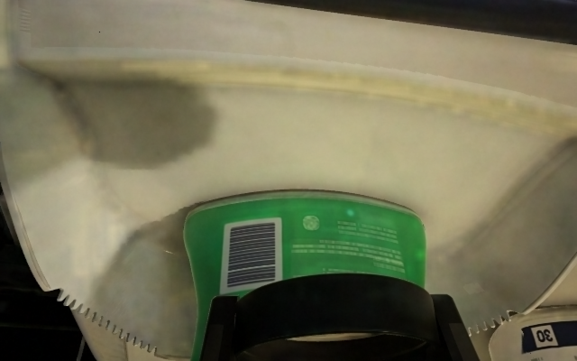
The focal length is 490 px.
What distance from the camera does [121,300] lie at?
0.833 ft

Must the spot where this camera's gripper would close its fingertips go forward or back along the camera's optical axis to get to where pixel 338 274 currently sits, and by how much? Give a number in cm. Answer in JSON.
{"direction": "back", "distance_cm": 2.7}

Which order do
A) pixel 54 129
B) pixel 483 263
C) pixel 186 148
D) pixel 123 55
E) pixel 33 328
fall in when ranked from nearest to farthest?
pixel 123 55
pixel 54 129
pixel 186 148
pixel 483 263
pixel 33 328

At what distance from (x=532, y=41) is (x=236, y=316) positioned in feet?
0.472

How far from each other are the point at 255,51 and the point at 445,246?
0.167m

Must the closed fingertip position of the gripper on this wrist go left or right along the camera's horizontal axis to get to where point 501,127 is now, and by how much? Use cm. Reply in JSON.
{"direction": "right", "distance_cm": 8.1}

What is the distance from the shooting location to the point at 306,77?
18.2 cm

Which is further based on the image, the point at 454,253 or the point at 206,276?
the point at 454,253

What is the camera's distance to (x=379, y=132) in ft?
0.701

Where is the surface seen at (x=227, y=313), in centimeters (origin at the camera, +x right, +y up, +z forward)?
(-1.4, -3.1, 11.7)

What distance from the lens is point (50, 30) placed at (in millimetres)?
166

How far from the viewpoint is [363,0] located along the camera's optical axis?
165mm

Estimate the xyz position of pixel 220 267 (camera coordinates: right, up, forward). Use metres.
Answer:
(-0.030, -0.039, 0.220)

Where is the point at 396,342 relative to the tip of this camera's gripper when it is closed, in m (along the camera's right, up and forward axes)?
(0.019, -0.009, 0.004)

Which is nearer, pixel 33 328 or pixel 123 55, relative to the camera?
pixel 123 55

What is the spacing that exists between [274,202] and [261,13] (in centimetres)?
9.7

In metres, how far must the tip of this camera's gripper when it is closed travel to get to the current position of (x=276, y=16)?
0.099

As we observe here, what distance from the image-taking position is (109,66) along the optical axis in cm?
17.7

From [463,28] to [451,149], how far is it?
6.4 cm

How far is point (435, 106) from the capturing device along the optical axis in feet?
0.668

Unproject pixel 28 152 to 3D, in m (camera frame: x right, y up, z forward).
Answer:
(-0.099, 0.010, 0.187)

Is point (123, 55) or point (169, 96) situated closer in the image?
point (123, 55)

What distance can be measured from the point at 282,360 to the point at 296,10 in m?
0.111

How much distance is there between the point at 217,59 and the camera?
173mm

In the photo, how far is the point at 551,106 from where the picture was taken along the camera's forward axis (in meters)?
0.192

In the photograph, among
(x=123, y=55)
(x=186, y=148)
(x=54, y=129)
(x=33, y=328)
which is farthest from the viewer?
(x=33, y=328)

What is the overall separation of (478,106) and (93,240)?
18.6 centimetres
